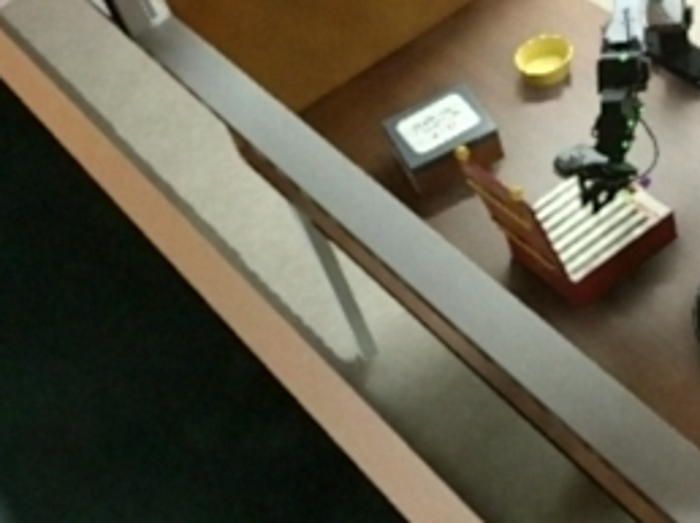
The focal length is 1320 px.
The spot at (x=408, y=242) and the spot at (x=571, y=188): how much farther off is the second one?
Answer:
approximately 0.43 m
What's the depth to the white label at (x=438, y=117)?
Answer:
approximately 2.69 m
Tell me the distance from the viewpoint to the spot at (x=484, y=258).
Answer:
approximately 2.51 m
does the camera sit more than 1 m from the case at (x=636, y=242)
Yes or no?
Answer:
yes
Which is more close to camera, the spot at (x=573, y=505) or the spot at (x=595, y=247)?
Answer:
the spot at (x=595, y=247)
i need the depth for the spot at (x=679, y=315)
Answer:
approximately 2.28 m
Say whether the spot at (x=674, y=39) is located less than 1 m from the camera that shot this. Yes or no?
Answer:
no
